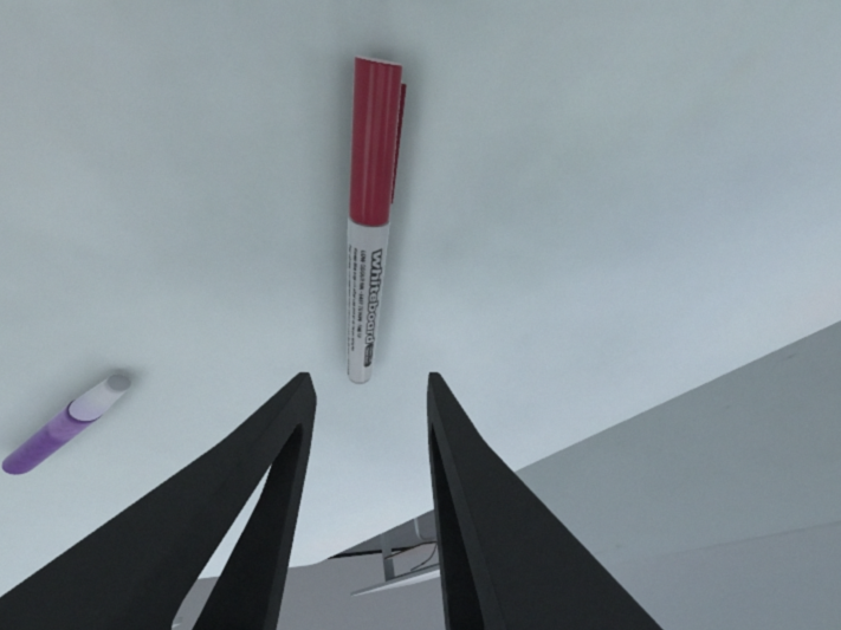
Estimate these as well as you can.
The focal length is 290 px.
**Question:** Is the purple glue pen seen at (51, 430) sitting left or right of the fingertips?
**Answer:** Left.

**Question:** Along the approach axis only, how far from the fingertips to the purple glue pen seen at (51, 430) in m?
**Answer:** Roughly 0.029m.

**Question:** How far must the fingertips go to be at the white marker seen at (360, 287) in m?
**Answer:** 0.050m, roughly.

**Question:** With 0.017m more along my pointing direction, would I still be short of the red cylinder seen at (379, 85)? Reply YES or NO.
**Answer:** YES

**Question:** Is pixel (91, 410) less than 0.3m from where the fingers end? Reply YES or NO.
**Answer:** YES

